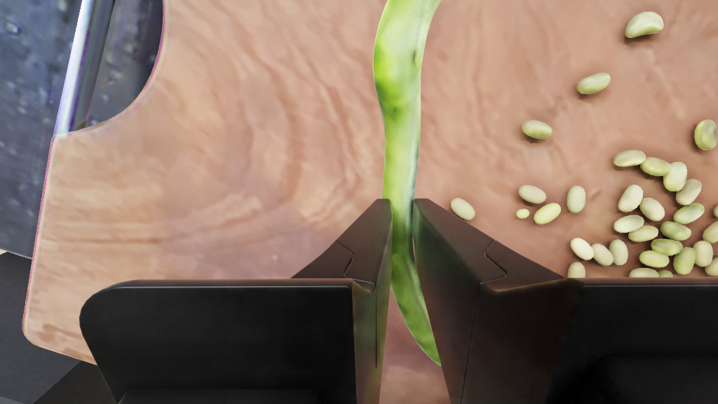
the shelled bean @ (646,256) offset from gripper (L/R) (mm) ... right: 109
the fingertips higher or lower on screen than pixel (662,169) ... lower
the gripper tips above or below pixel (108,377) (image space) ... above
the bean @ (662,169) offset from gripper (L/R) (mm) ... right: 109
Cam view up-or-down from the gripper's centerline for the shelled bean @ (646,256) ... down
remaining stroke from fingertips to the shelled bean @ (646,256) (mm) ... 35
